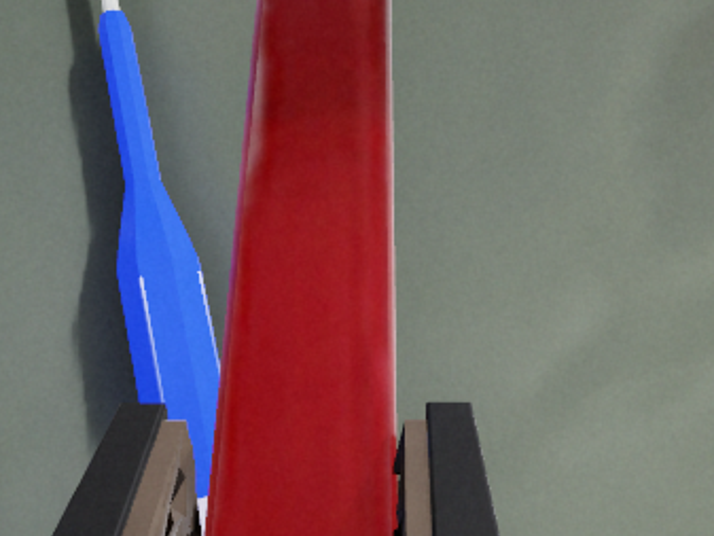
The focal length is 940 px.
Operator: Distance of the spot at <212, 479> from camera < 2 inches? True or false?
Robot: False.
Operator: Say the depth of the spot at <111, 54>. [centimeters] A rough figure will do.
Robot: 17 centimeters.
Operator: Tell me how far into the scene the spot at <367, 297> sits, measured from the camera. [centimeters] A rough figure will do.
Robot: 9 centimeters.
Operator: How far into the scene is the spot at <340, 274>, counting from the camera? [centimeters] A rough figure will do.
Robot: 9 centimeters.
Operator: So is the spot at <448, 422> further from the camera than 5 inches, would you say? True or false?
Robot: False.
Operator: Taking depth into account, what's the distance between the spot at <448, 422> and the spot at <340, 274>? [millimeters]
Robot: 17 millimeters.
